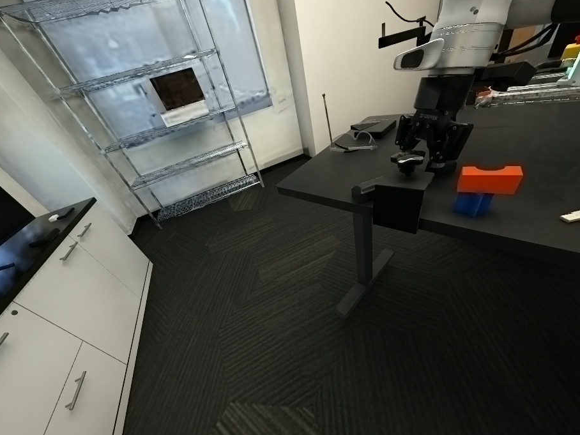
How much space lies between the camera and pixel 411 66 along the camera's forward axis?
360 millimetres

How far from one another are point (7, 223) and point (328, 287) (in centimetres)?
173.6

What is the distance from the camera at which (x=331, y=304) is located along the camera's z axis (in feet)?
3.748

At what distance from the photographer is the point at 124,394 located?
3.041ft

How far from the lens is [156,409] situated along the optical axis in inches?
34.87

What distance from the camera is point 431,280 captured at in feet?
3.744

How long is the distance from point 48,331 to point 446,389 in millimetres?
1544

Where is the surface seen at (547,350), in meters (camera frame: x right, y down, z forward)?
(0.996, 0.522, 0.812)

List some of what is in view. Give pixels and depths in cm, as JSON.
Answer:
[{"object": "blue block", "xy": [467, 206], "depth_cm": 33.6}, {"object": "clear safety glasses", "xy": [342, 138], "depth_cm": 71.2}]

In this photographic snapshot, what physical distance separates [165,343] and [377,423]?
1133 millimetres

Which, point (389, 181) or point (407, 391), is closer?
point (389, 181)

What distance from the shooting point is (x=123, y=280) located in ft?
4.274

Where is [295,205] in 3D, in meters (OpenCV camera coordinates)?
(0.046, -0.108, 2.080)

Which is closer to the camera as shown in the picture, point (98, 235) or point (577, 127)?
point (577, 127)

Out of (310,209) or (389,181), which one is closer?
(389,181)

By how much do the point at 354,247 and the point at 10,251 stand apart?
6.145 feet

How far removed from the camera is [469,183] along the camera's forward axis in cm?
31.7

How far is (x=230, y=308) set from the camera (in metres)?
1.249
